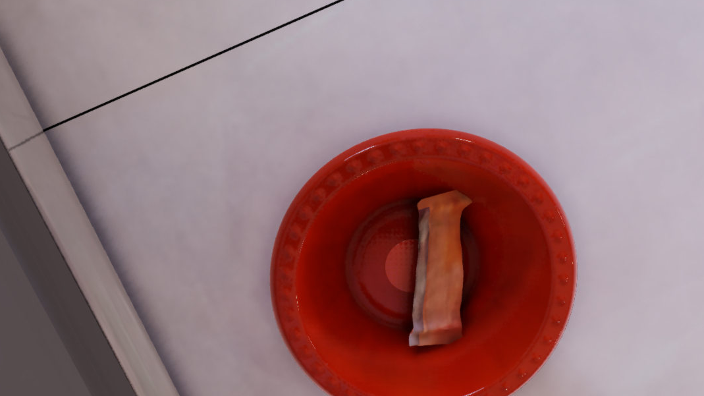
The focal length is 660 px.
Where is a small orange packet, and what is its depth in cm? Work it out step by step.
Pixel: (434, 239)
Endpoints: (435, 344), (445, 192)
Apparent size = √((445 − 435)² + (344 − 192)²) = 152 px
Physical size ≈ 8.3 cm
Distance = focal length × physical size ÷ apparent size = 660 × 8.3 ÷ 152 = 36.0 cm
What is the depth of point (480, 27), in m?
0.338
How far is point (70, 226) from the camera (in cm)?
32.6
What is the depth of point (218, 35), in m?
0.345
